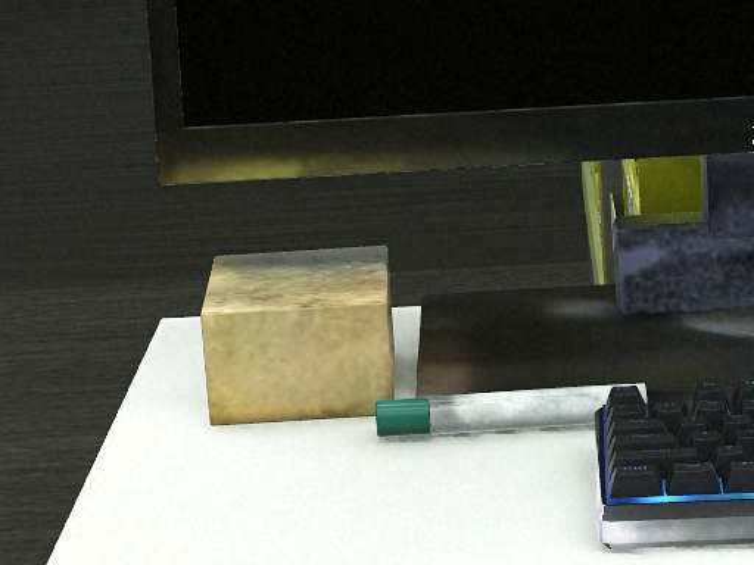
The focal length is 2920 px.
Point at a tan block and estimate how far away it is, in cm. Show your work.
Position in the image: (255, 327)
Opposite edges: (203, 341), (392, 329)
Size in pixels = √((392 - 203)² + (341 - 329)²) = 189 px
Real size ≈ 9.1 cm
Distance = focal length · real size / size in pixels = 2920 · 9.1 / 189 = 140.6 cm
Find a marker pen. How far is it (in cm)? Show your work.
Position in the image: (541, 402)
Opposite edges: (494, 393), (496, 429)
Size in pixels = √((496 - 494)² + (429 - 393)²) = 36 px
Real size ≈ 1.7 cm
Distance = focal length · real size / size in pixels = 2920 · 1.7 / 36 = 137.9 cm
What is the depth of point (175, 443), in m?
1.394
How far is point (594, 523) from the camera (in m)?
1.250
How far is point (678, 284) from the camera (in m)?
1.498
